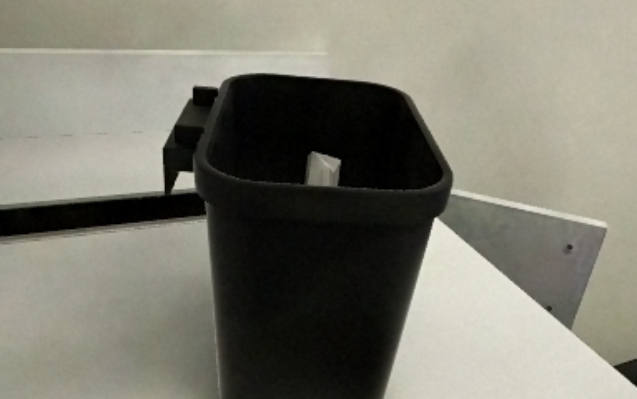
<question>From the camera's viewpoint, is the black bin @ (311, 301) closer in than the surface at (634, 211)? True or false?</question>
<answer>true</answer>
<question>How far from the camera would you say the surface at (496, 77) is? Measure in inches. Reply in plain English.</question>
<answer>Somewhere near 38.2 in.</answer>
<question>What's the z-distance of the surface at (321, 27) from the camera? Measure in inches. Reply in plain English.</question>
<answer>Maybe 32.2 in.</answer>
<question>Quick one: the surface at (90, 320) or the surface at (39, 253), which is farther out from the camera? Reply in plain English.</question>
<answer>The surface at (39, 253), it's more distant.</answer>
